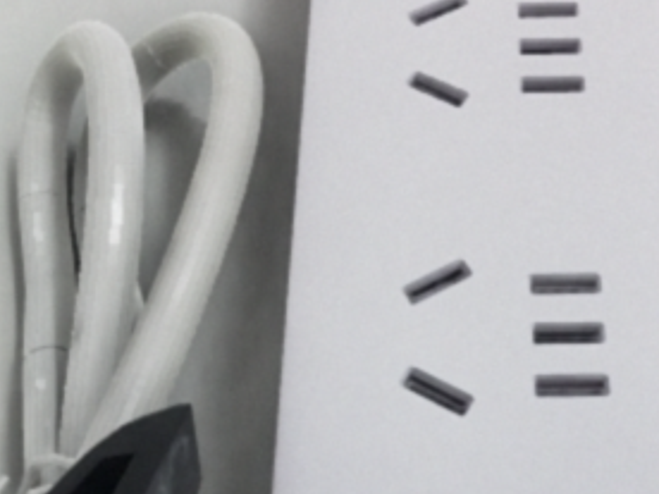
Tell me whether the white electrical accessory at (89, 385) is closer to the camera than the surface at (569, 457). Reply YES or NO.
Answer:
NO.
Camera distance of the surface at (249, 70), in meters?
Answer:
Around 0.154 m.
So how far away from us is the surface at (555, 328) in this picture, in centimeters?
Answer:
11.9 cm from the camera.
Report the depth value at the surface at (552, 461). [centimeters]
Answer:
Depth: 11.0 cm.
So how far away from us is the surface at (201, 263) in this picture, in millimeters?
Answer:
That's 137 mm.
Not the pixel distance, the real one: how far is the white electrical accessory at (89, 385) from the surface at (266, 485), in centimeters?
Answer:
Estimated: 2.8 cm.
